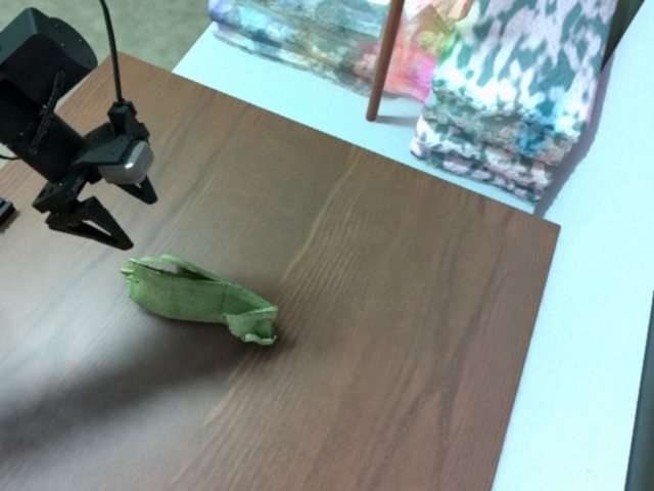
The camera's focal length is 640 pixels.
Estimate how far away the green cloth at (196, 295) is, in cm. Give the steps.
Actual size ~ 20.2 cm
Opposite edges: (120, 270), (273, 321)
Size in pixels = sqrt((273 - 120)**2 + (321 - 270)**2) = 161 px
Distance from the camera = focal length * actual size / size in pixels = 640 * 20.2 / 161 = 80.3 cm
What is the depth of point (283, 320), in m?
0.86
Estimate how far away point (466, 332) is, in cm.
87.9
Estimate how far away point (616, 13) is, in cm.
136.1
